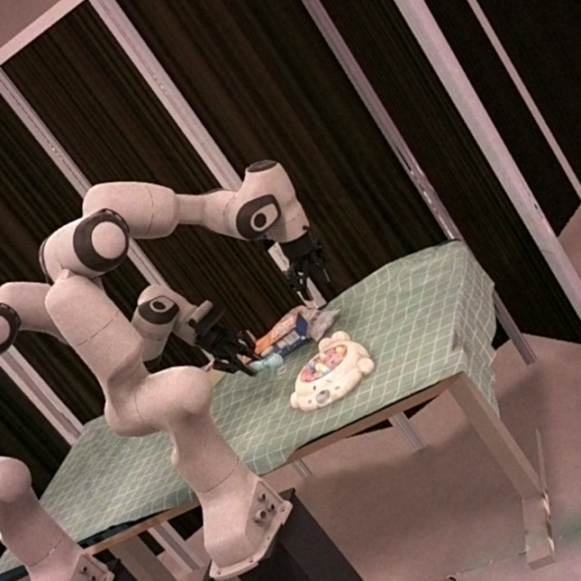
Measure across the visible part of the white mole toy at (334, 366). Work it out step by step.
Physical size ≈ 21.9 cm
Opposite edges: (292, 406), (358, 344)
Size in the image = √((358 - 292)² + (406 - 344)²) = 91 px
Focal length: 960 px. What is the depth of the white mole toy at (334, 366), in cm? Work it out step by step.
Depth = focal length × physical size / size in the image = 960 × 21.9 / 91 = 231.0 cm
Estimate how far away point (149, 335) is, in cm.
230.2
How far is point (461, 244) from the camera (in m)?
2.583
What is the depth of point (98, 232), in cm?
172.3
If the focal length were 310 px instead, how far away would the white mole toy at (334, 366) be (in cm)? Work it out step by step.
Depth = focal length × physical size / size in the image = 310 × 21.9 / 91 = 74.6 cm
